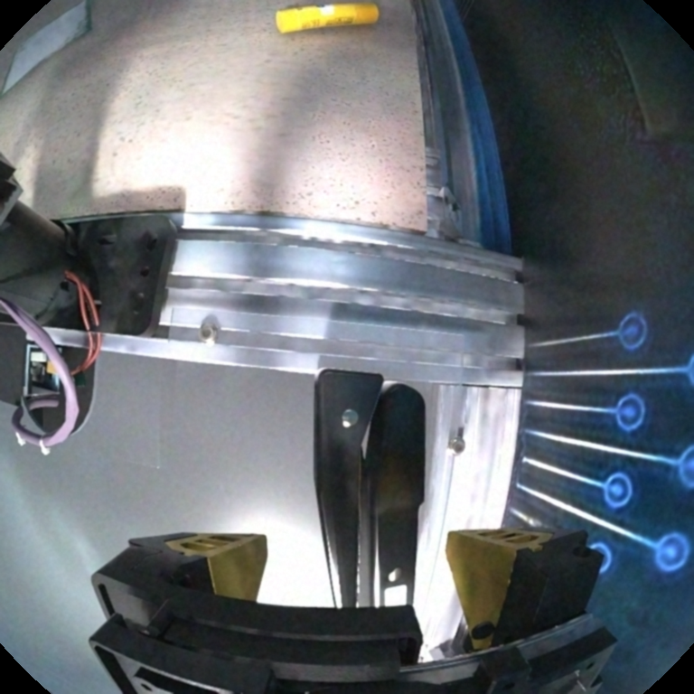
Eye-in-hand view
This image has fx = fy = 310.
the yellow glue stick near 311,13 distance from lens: 7 inches
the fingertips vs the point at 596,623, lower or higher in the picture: higher
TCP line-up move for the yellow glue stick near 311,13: 1 inch left; 15 inches up
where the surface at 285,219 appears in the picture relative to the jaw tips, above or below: above
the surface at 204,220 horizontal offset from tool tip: 4 inches left
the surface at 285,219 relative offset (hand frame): 2 inches left; 7 inches up; 2 inches forward
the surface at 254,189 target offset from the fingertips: 2 inches left; 7 inches up; 1 inch forward
